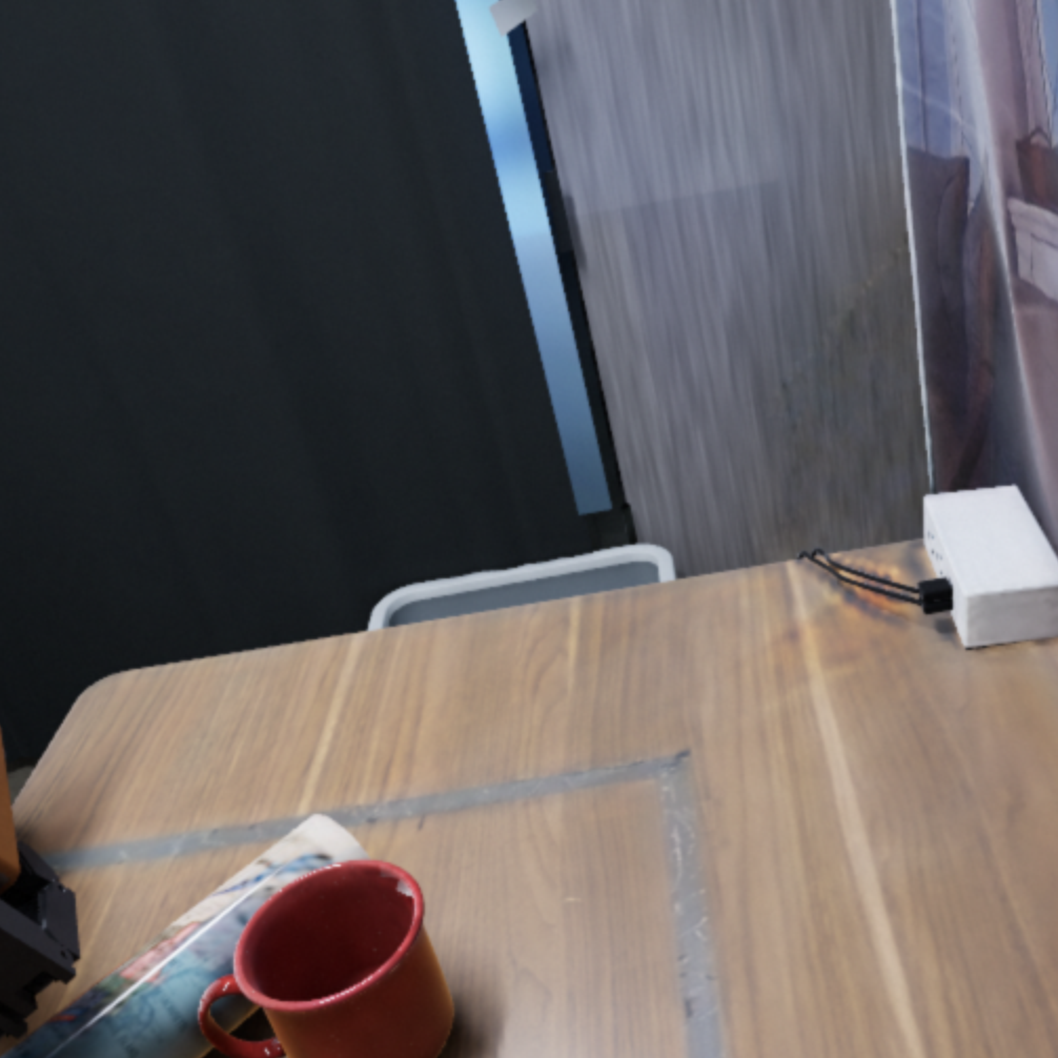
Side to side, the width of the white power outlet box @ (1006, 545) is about 8.8 centimetres.
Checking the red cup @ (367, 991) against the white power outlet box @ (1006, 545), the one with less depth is the red cup.
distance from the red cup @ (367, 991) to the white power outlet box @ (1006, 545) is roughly 50.3 centimetres
